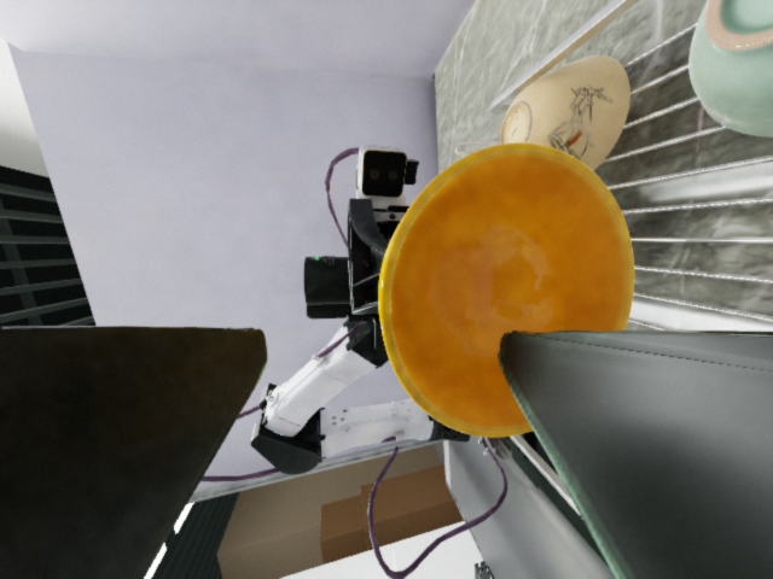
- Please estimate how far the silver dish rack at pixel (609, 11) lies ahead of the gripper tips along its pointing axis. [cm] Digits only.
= 18.4
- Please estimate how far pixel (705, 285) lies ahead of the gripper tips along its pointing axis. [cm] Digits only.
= 12.0
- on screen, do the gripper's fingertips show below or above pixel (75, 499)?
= above
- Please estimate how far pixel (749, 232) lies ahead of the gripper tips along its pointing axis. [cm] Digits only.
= 12.0
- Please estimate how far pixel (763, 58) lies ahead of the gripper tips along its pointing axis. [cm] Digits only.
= 9.2
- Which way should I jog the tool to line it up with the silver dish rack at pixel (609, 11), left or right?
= right
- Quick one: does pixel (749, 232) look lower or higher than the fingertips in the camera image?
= higher
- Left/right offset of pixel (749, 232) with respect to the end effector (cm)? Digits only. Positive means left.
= -26.4
